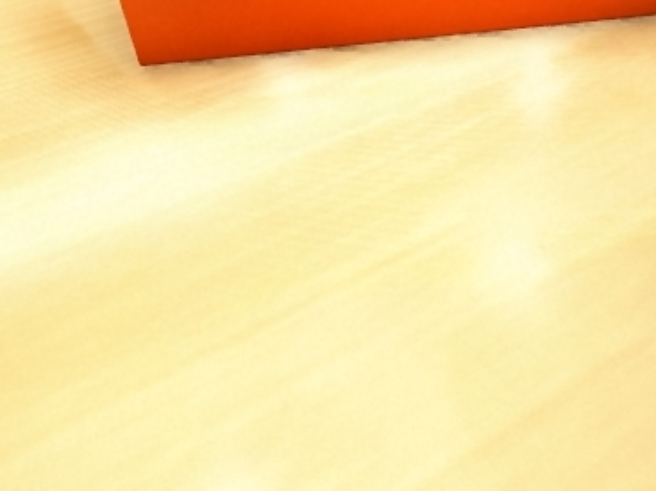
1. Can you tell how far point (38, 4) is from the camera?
About 7.8 in from the camera.
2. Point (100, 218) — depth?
The depth is 5.0 in.
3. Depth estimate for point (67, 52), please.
It's about 6.9 in away.
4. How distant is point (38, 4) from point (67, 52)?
Just about 1.5 in.
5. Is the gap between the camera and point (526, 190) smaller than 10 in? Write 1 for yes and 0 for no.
1
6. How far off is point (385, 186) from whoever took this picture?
It's 4.9 in away.
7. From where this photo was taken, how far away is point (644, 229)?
Roughly 4.3 in.
